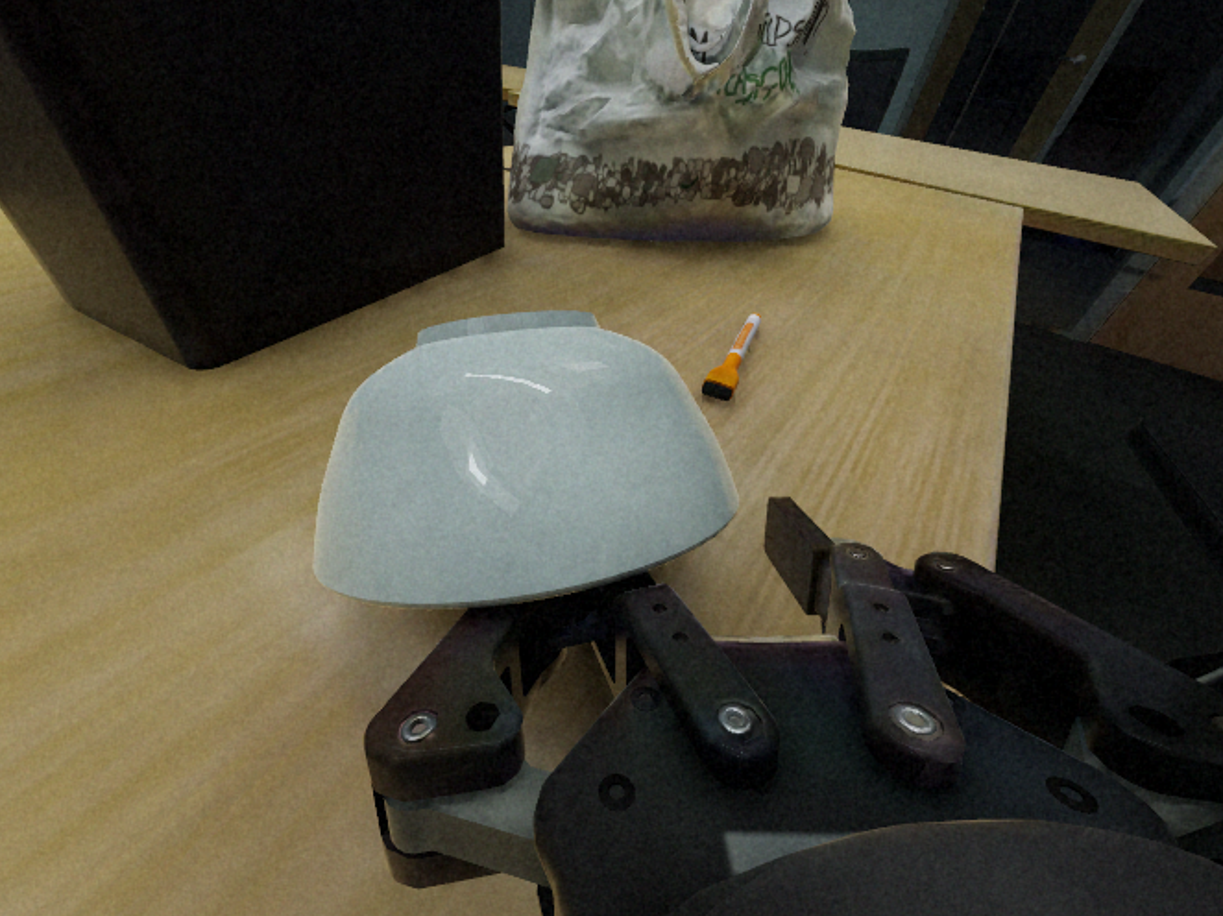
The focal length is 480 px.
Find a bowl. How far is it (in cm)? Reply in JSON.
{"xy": [616, 436], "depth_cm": 10.7}
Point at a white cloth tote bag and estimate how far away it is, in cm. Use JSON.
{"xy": [710, 104], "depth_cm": 39.7}
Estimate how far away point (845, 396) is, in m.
0.31
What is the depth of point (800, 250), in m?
0.53
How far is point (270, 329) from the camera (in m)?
0.28
